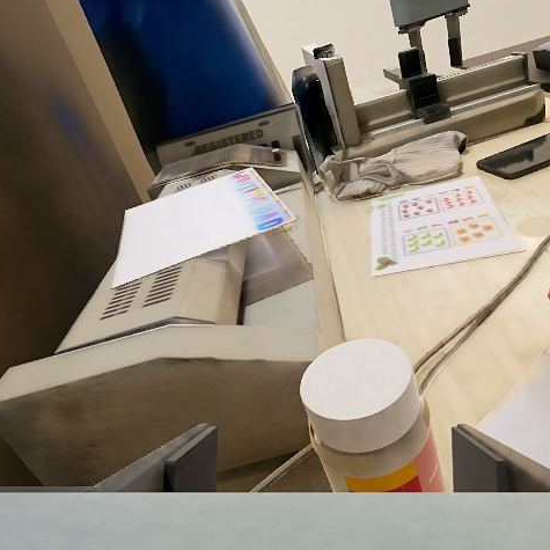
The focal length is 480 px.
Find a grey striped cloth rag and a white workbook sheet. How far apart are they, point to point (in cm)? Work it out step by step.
Grey striped cloth rag: pixel (343, 183), depth ≈ 71.9 cm
White workbook sheet: pixel (473, 217), depth ≈ 54.7 cm
Difference in the image plane ≈ 15.9 cm
Depth difference = 71.9 − 54.7 = 17.2 cm
Total distance = √(difference in the image plane² + depth difference²) = √(15.9² + 17.2²) = 23.4 cm
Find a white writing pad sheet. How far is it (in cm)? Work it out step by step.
Location: (240, 210)
Edges: (118, 250), (273, 192)
Span in pixels = √((273 − 118)² + (250 − 192)²) = 165 px
True span ≈ 15.2 cm
Distance = focal length × true span ÷ span in pixels = 480 × 15.2 ÷ 165 = 44.2 cm
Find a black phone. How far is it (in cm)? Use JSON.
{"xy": [511, 158], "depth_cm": 65.1}
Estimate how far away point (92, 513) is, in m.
0.069
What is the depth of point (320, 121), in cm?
75.4
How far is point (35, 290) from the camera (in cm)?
68.7
